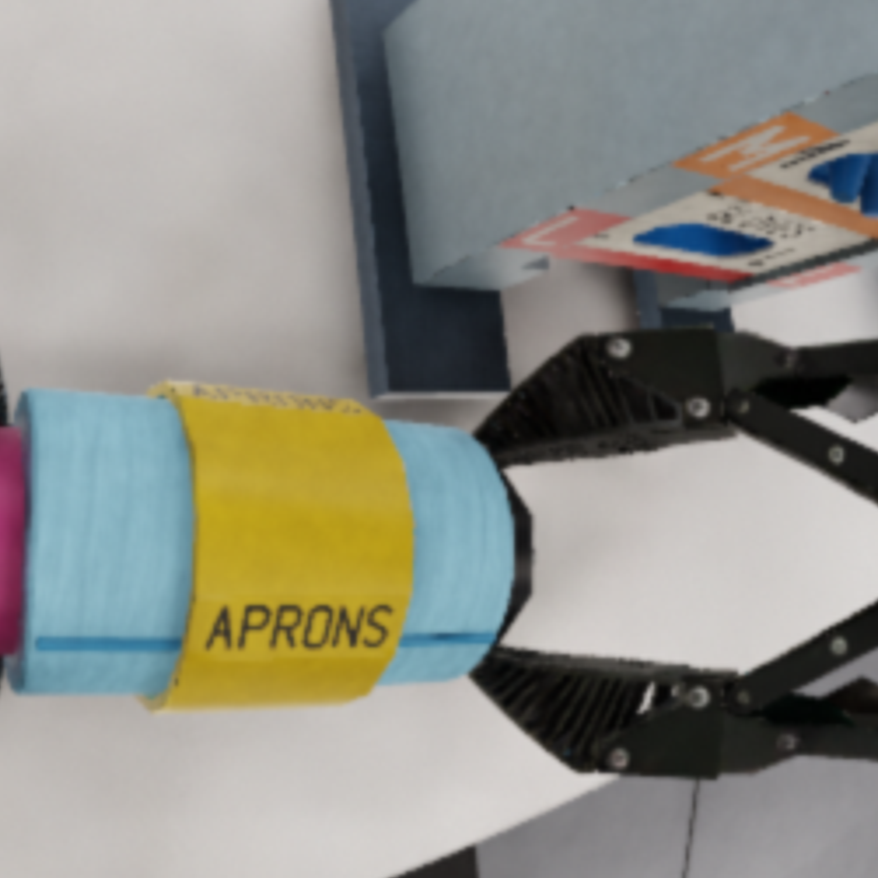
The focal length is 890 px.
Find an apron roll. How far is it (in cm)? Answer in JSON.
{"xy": [131, 473], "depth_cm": 17.0}
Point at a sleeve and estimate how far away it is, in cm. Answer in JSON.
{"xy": [313, 498], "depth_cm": 18.0}
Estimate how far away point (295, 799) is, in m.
0.26
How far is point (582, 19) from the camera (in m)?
0.19
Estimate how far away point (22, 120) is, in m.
0.24
